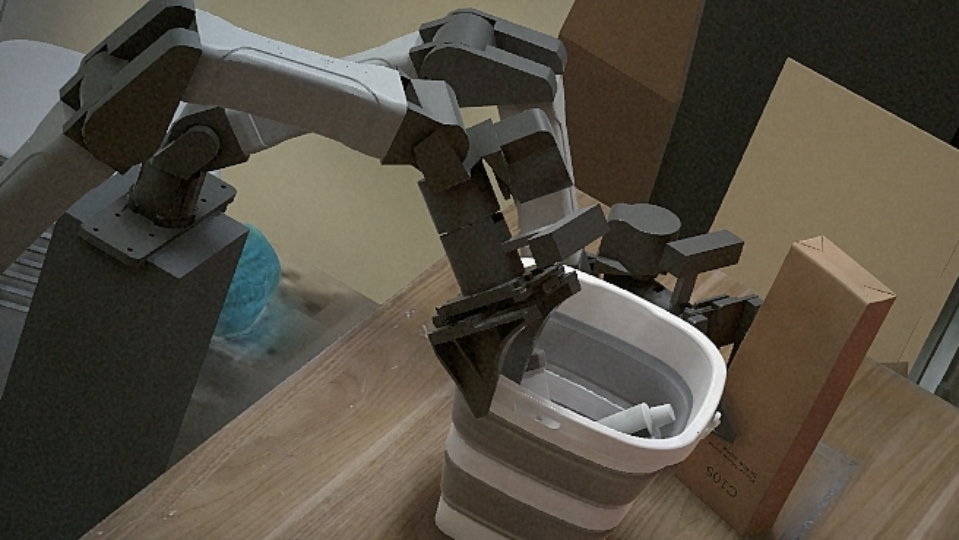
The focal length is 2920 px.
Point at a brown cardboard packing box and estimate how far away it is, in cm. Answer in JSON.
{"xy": [772, 385], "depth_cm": 272.1}
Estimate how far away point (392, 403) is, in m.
2.75
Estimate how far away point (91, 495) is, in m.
2.95
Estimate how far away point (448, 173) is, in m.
2.38
